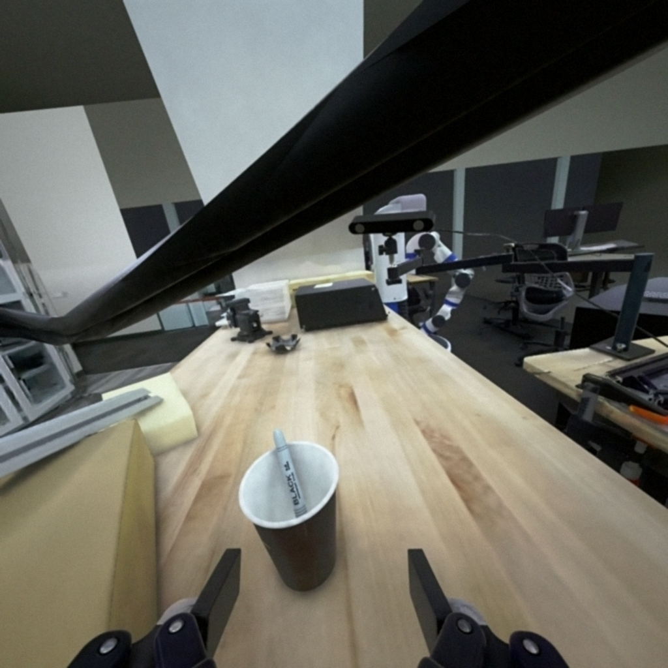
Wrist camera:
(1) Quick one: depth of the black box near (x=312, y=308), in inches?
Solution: I'd say 38 in.
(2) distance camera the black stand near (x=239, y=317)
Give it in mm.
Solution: Looks like 1004 mm.
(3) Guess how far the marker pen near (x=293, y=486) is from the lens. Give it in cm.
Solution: Depth: 25 cm.
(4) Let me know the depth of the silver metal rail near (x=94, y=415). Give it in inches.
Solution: It's about 15 in away.
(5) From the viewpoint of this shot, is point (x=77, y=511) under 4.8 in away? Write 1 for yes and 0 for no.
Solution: 0
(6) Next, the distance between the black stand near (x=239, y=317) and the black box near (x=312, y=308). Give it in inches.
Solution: approx 12 in
